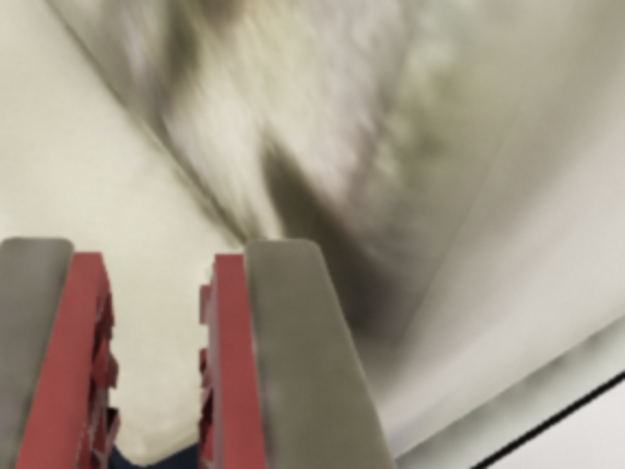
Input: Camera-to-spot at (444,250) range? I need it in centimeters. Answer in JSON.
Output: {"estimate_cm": 9.5}
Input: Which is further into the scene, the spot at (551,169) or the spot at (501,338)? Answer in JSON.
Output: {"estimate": "spot at (501,338)"}
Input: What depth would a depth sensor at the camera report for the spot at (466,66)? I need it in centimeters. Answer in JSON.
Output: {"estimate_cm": 7.7}
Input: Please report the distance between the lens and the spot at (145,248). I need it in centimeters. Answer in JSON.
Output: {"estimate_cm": 11.5}
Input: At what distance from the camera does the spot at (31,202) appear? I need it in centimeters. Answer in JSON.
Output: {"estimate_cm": 11.6}
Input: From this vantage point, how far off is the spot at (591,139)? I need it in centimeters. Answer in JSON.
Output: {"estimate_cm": 8.8}
